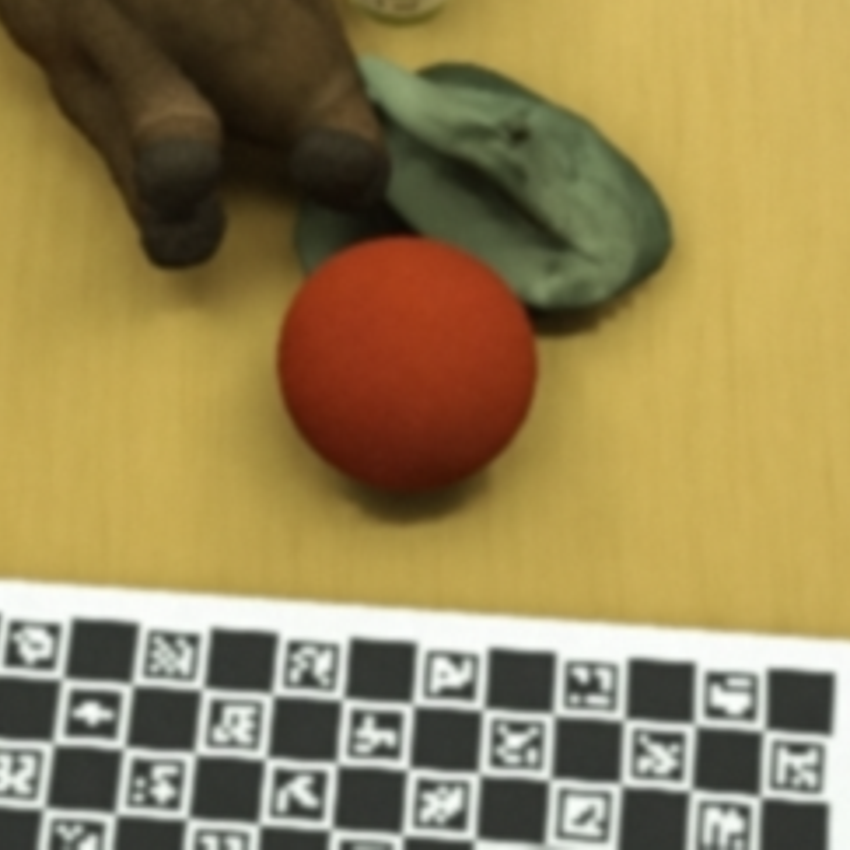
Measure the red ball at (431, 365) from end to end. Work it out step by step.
True size ≈ 7.9 cm
Edges: (277, 365), (537, 365)
Size in pixels = 537 - 277 = 260 px
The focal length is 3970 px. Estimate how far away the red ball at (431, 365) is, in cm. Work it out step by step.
Depth = focal length · true size / size in pixels = 3970 · 7.9 / 260 = 120.6 cm
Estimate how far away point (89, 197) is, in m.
1.301
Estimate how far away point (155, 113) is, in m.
1.224
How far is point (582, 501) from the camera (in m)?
1.235
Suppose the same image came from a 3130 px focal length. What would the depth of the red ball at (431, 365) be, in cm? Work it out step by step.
Depth = focal length · true size / size in pixels = 3130 · 7.9 / 260 = 95.1 cm
